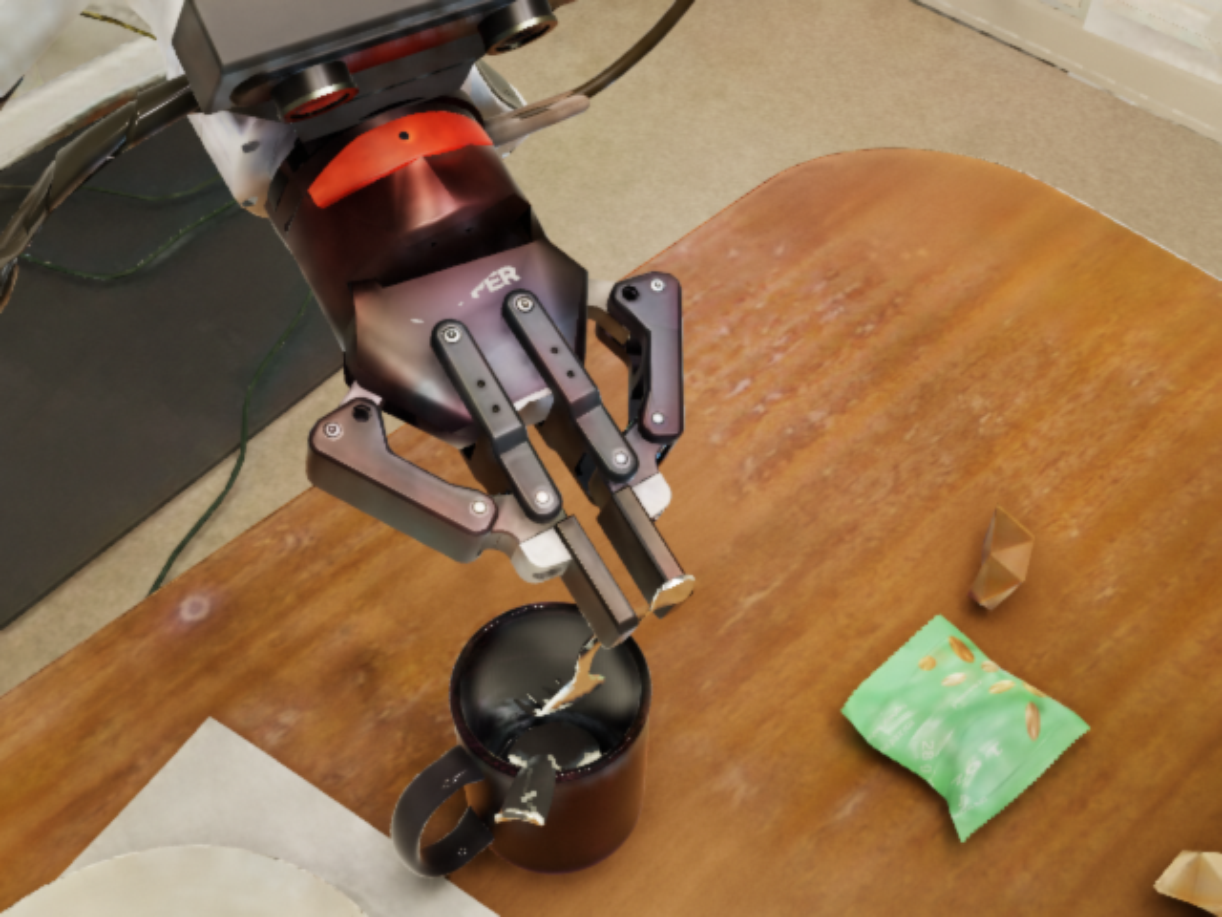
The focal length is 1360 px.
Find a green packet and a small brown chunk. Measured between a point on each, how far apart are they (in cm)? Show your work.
Green packet: pixel (949, 730), depth ≈ 63.0 cm
Small brown chunk: pixel (1012, 560), depth ≈ 67.8 cm
Offset across the image ≈ 8.7 cm
Depth offset = 67.8 − 63.0 = 4.8 cm
Straight-line distance = √(offset across the image² + depth offset²) = √(8.7² + 4.8²) = 9.9 cm
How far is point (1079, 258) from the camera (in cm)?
85.2
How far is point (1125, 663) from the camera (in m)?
0.67
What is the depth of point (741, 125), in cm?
224.8
